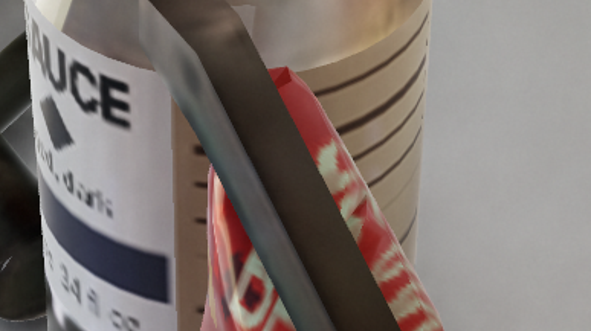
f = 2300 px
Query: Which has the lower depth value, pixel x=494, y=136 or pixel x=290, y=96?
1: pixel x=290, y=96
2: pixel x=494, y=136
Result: 1
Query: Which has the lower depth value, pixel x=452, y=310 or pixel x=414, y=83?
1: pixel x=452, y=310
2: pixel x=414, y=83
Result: 2
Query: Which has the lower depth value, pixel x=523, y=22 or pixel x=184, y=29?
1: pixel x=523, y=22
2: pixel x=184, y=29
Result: 2
